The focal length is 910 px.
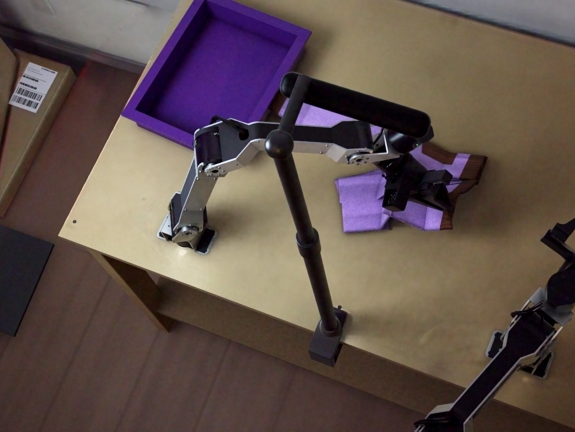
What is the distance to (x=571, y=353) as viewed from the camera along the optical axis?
169.8cm

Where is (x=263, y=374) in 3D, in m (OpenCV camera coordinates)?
(-0.068, 0.440, 2.531)

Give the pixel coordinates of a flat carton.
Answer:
(40,78)

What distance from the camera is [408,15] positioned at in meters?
2.01

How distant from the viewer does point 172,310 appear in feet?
7.95

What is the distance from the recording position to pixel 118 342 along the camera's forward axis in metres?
2.61

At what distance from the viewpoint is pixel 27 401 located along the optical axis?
2.57 meters

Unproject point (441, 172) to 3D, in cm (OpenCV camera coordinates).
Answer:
(27.0, -7.6, 159.9)

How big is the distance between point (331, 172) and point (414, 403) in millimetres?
710

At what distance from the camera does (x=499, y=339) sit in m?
1.72

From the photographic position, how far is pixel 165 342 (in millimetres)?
2595

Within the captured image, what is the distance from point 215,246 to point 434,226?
443mm

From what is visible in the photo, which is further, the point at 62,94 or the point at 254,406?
the point at 62,94

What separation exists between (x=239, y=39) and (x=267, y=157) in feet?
0.98

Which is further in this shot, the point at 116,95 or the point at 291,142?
the point at 116,95

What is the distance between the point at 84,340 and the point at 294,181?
1709mm

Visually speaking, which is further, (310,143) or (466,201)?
(466,201)

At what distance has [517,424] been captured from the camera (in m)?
2.22
